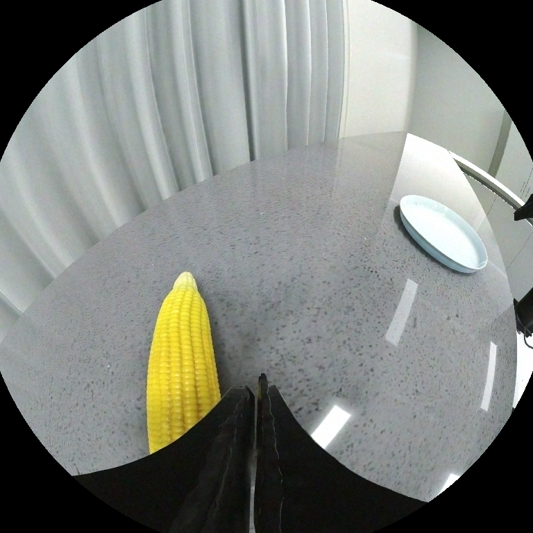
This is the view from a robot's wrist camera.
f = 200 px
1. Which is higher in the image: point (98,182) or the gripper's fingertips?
Point (98,182)
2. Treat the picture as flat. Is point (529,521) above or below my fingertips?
Below
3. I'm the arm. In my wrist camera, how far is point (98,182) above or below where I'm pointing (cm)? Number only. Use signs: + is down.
-18.4
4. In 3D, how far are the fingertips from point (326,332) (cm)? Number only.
9.6
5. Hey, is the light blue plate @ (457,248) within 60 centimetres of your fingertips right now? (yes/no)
Yes
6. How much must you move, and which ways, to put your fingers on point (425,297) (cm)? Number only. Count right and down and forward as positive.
[16.1, -2.4, 9.2]
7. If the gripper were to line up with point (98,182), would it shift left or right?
left
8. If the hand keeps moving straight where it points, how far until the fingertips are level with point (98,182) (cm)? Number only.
13.1
